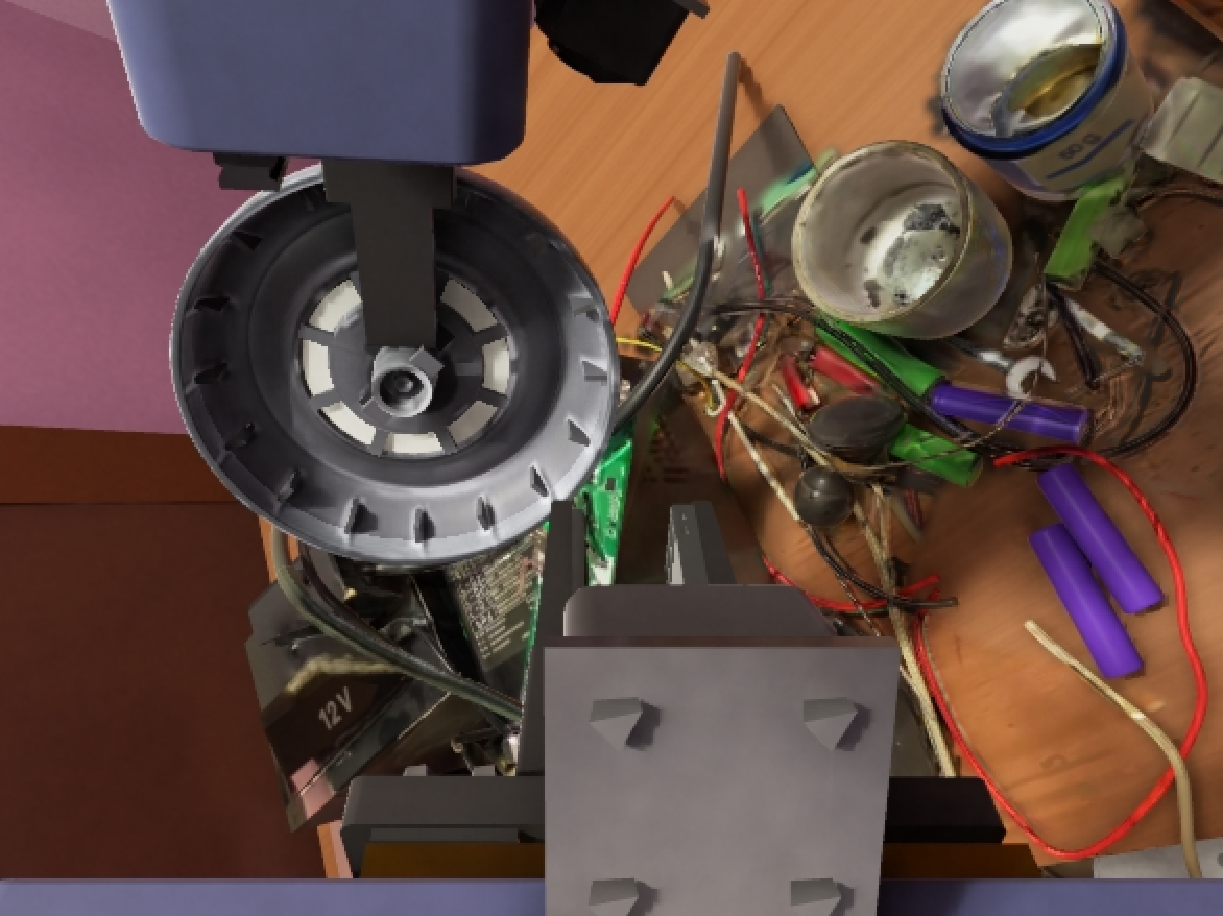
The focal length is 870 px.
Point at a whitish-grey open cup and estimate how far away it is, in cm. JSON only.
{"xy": [950, 243], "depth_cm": 41.9}
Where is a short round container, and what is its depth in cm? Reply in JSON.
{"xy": [1027, 105], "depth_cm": 34.8}
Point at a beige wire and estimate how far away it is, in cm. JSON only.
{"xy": [1063, 658], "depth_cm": 38.7}
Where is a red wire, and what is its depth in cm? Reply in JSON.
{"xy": [1173, 560], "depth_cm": 36.2}
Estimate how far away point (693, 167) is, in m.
0.531
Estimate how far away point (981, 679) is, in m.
0.415
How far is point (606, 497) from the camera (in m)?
0.386
